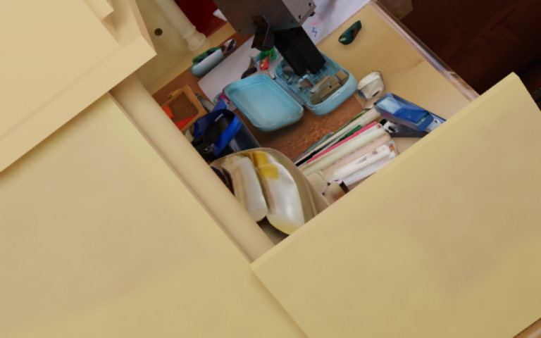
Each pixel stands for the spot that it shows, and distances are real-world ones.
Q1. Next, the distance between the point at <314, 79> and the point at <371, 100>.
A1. 0.19 metres

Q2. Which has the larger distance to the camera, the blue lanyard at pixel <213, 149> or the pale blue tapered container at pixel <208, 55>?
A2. the pale blue tapered container

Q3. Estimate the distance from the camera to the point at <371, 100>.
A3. 1.66 metres

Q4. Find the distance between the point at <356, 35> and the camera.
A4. 1.87 metres

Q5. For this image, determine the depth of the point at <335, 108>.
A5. 1.72 metres

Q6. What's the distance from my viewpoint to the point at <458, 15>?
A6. 3.44 metres

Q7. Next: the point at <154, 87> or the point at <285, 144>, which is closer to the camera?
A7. the point at <285, 144>

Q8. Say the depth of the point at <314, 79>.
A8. 1.83 metres

